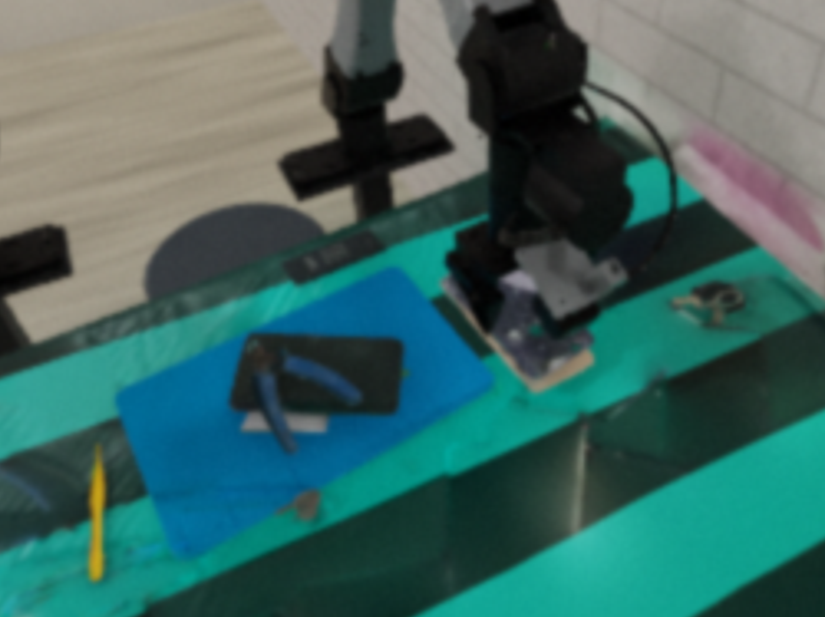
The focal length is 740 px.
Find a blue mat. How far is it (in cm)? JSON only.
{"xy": [212, 493], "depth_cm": 58.2}
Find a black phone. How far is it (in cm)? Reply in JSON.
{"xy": [364, 364], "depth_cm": 63.9}
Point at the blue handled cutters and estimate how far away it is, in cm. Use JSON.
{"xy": [265, 404], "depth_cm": 61.5}
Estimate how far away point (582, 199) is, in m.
0.498
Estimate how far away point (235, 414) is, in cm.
64.0
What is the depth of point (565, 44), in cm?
52.0
